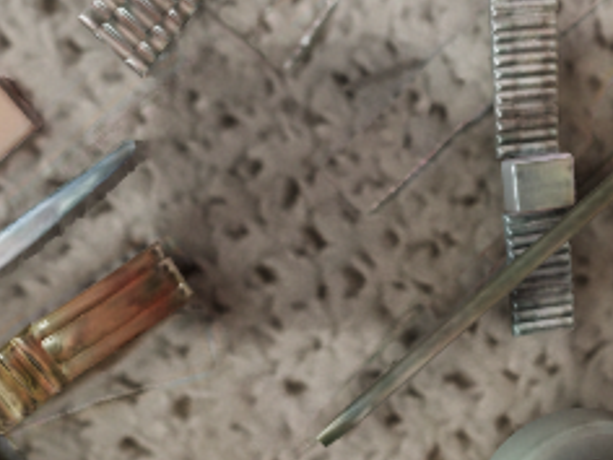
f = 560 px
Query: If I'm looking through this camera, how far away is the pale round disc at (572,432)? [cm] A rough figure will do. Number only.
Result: 17
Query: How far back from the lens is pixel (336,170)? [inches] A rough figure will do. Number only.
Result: 6
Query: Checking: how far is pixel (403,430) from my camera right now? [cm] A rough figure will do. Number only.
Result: 17
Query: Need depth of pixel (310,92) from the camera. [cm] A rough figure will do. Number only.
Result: 14
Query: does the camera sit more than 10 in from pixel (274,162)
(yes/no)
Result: No.
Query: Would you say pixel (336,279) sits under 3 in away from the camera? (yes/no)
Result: No.
